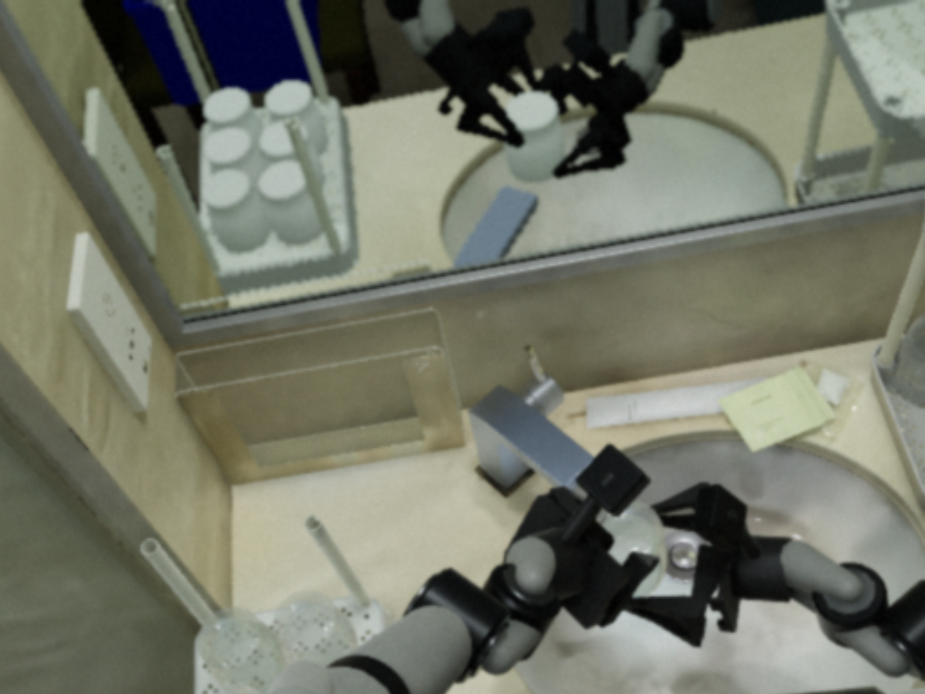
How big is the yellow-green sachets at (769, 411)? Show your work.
Physical span ≈ 8.5 cm
Edges: (733, 426), (807, 397)
Apparent span = √((807 − 733)² + (426 − 397)²) = 79 px
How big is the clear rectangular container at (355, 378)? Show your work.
Physical span ≈ 27.3 cm
Edges: (191, 422), (453, 376)
Apparent span = √((453 − 191)² + (422 − 376)²) = 266 px
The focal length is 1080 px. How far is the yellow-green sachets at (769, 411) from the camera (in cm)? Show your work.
Depth = focal length × physical span ÷ apparent span = 1080 × 8.5 ÷ 79 = 116.2 cm
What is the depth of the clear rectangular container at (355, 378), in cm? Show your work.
Depth = focal length × physical span ÷ apparent span = 1080 × 27.3 ÷ 266 = 110.8 cm
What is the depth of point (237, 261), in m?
0.997
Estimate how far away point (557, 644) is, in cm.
120.2
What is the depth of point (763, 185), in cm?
99.4
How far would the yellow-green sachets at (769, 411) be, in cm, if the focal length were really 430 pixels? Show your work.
Depth = focal length × physical span ÷ apparent span = 430 × 8.5 ÷ 79 = 46.3 cm
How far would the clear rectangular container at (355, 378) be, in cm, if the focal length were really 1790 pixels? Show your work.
Depth = focal length × physical span ÷ apparent span = 1790 × 27.3 ÷ 266 = 183.7 cm
